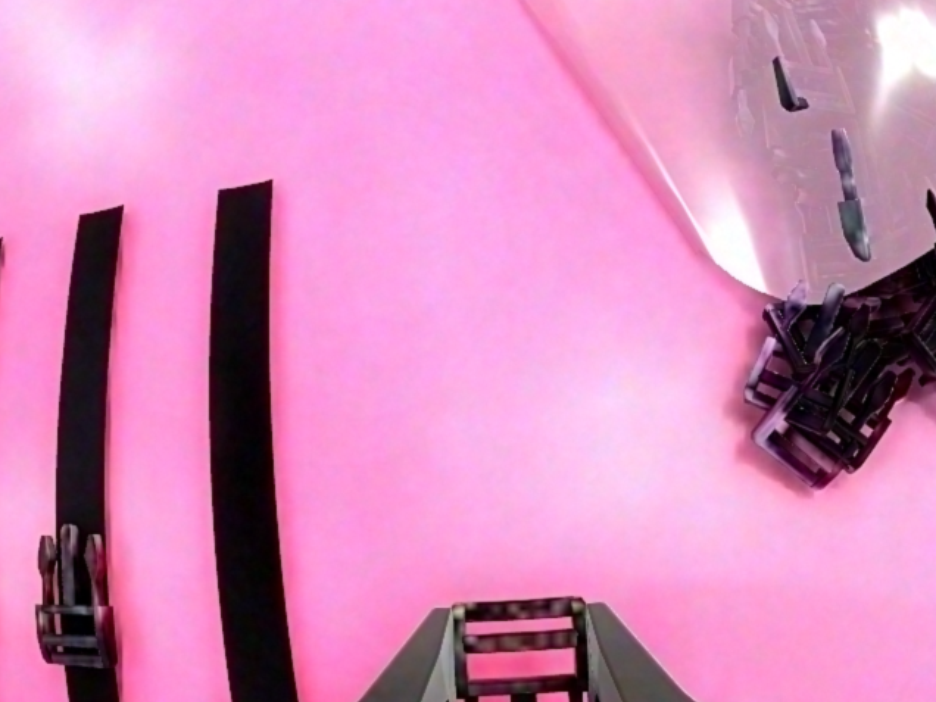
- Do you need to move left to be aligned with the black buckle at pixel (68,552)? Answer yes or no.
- yes
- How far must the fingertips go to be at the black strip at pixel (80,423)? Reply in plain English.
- The fingertips are 0.129 meters from the black strip at pixel (80,423).
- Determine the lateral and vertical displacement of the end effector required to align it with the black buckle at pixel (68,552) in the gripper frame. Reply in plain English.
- In the gripper's own frame, pointing the fingers straight at the black buckle at pixel (68,552) calls for a shift of 0.112 meters to the left and 0.016 meters down.
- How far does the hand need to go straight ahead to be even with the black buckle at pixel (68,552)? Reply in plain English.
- That'd be 0.032 meters.
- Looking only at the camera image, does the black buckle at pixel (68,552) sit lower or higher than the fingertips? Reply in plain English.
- In the camera image, the black buckle at pixel (68,552) appears higher than the fingertips.
